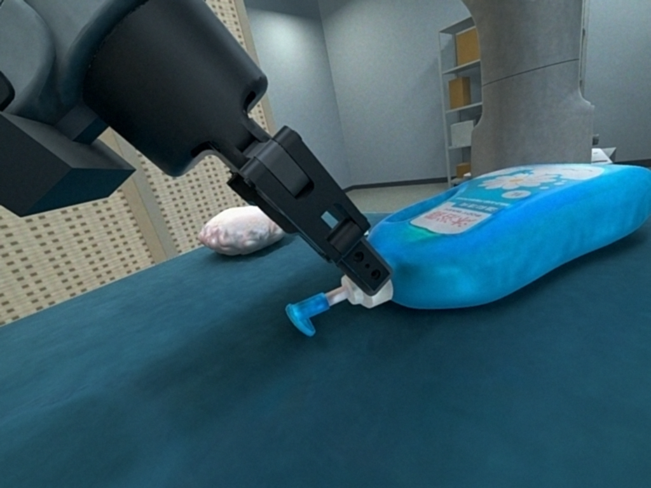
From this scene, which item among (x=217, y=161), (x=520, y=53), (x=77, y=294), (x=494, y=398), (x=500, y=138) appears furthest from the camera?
(x=217, y=161)

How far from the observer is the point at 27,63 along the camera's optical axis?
100mm

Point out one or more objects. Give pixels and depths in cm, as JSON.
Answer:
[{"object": "blue pump bottle", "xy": [446, 260], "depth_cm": 17.7}]

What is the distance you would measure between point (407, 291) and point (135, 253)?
0.828m

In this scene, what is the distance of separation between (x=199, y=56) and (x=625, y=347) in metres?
0.239

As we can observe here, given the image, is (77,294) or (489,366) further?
(77,294)

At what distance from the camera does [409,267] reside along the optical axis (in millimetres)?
185

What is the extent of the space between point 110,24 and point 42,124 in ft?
0.163

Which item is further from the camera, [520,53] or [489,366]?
[520,53]

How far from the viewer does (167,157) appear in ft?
0.430

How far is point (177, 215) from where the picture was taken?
0.853m

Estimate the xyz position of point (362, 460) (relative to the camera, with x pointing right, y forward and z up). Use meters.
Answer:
(0.016, 0.120, -0.091)

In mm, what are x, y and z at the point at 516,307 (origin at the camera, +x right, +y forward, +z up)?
(125, 187, -42)

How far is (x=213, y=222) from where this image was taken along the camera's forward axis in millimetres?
420

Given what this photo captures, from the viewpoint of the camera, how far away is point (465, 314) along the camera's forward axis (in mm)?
193

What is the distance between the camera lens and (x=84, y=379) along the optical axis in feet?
0.720

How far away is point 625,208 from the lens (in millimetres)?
204

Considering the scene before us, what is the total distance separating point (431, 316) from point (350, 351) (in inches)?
2.43
